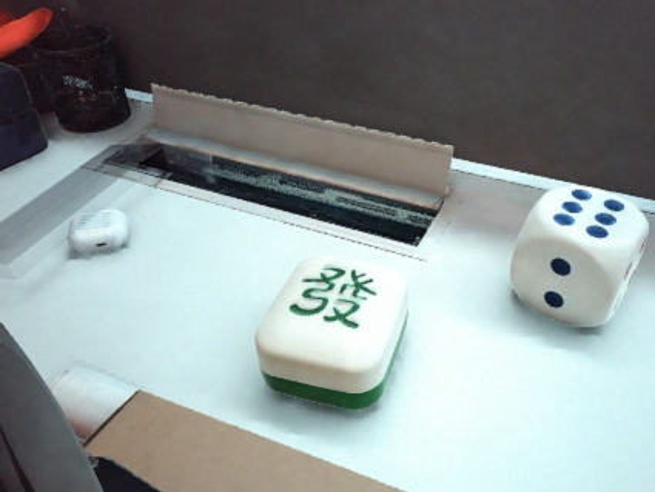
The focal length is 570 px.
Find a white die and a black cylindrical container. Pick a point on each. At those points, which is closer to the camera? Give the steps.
White die: pixel (601, 242), depth ≈ 39.8 cm
Black cylindrical container: pixel (82, 122), depth ≈ 67.0 cm
Comparison: 39.8 < 67.0
Answer: white die
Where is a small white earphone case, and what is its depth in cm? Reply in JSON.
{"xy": [91, 238], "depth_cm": 49.4}
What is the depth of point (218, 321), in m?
0.444
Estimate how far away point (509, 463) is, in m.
0.353
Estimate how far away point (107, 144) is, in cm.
66.1
